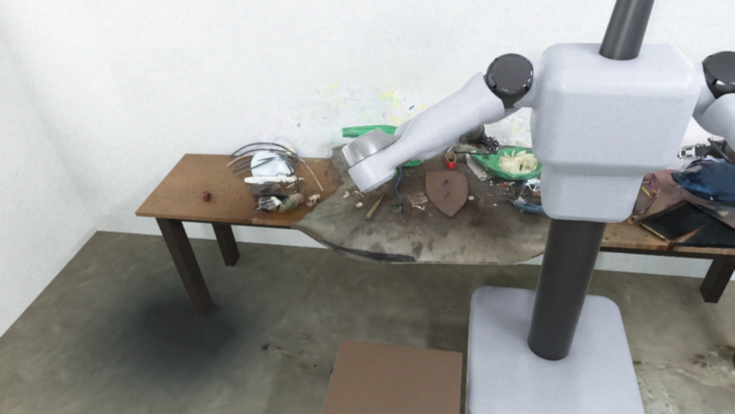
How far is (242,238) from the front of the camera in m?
2.46

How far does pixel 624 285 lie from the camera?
6.860ft

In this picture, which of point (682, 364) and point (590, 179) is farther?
point (682, 364)

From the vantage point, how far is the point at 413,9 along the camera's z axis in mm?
1648

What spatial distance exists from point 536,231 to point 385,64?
76.2cm

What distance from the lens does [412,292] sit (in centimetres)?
214.2

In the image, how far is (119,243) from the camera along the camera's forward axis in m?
2.54

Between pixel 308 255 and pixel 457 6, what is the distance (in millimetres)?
1272

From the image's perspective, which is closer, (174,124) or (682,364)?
(682,364)

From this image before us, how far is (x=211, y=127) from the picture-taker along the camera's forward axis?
2090 mm

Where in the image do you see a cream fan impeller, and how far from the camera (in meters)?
[509, 166], 1.769 meters

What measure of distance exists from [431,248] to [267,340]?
82.9 centimetres

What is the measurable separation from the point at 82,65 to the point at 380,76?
3.918ft

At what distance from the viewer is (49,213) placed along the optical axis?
7.611 feet

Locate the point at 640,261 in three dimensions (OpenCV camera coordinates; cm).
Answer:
(112.5, 22.6, 210.4)

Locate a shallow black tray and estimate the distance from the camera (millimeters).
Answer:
(690, 231), 1502 millimeters

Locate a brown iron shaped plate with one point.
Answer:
[453, 190]

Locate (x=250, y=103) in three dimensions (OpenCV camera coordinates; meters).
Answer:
(-0.453, -0.402, 1.982)

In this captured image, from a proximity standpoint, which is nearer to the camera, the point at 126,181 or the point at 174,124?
the point at 174,124

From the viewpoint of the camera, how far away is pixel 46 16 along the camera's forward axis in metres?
1.91
